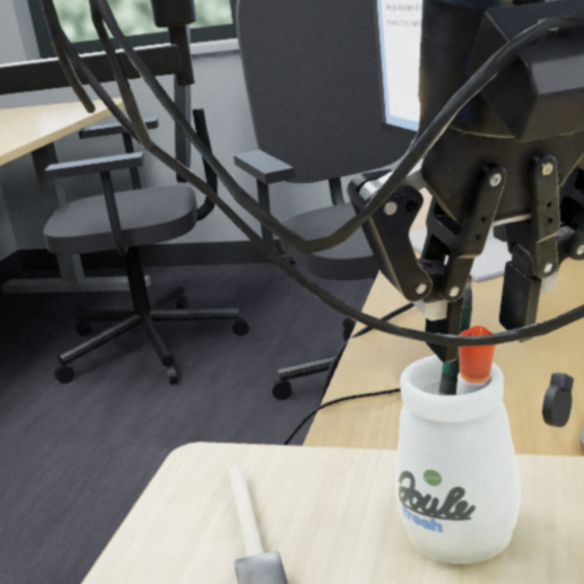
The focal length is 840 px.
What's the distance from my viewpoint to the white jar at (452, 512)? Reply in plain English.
The distance from the camera to the white jar at (452, 512) is 43.9 centimetres.
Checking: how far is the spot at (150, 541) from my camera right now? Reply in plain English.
The distance between the lens and the spot at (150, 541) is 50.8 centimetres.
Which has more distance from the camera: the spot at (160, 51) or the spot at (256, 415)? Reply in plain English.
Comparing the spot at (160, 51) and the spot at (256, 415), the more distant object is the spot at (256, 415).
